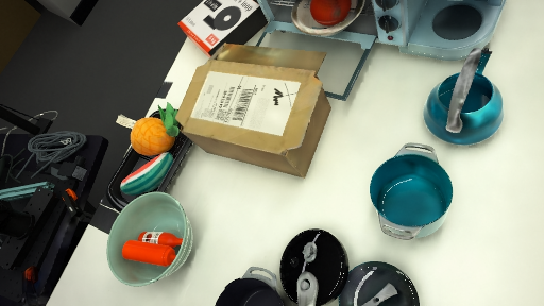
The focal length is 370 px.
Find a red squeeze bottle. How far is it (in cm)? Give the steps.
Pixel: (165, 254)
Edge pixels: (147, 263), (150, 243)
Apparent size = √((150 - 147)² + (263 - 243)²) = 20 px
True size ≈ 3.5 cm
Distance = focal length × true size / apparent size = 370 × 3.5 / 20 = 64.8 cm
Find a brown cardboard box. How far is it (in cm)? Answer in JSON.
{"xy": [283, 124], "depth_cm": 61.3}
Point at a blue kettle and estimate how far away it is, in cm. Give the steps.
Pixel: (466, 102)
Edge pixels: (447, 77), (497, 129)
Apparent size = √((497 - 447)² + (129 - 77)²) = 72 px
True size ≈ 11.3 cm
Distance = focal length × true size / apparent size = 370 × 11.3 / 72 = 58.1 cm
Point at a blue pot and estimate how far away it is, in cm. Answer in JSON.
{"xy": [404, 184], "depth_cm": 61.8}
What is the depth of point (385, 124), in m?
0.68
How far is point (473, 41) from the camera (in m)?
0.64
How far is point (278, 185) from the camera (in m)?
0.70
